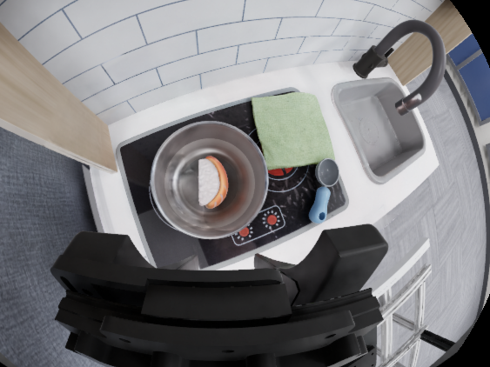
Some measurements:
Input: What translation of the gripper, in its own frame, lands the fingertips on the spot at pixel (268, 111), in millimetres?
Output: Right: 58 millimeters; up: 87 millimeters; forward: 161 millimeters.
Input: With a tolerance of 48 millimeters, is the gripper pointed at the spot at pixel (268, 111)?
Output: No.
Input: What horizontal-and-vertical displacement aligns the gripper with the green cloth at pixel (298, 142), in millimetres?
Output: Right: 96 millimeters; up: 55 millimeters.
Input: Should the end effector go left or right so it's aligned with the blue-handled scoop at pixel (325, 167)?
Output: Right.
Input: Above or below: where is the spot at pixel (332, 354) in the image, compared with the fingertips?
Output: Below.
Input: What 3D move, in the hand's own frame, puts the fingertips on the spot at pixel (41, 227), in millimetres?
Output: Left: 243 millimeters; down: 18 millimeters; forward: 31 millimeters.
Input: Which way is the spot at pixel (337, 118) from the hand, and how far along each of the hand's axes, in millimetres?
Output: Right: 177 millimeters; up: 84 millimeters; forward: 180 millimeters.
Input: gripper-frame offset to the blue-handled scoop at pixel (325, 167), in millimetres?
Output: Right: 136 millimeters; up: 27 millimeters; forward: 119 millimeters.
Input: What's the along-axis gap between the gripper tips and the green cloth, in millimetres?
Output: 135 millimeters.
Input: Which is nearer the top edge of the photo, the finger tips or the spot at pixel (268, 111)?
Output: The spot at pixel (268, 111).
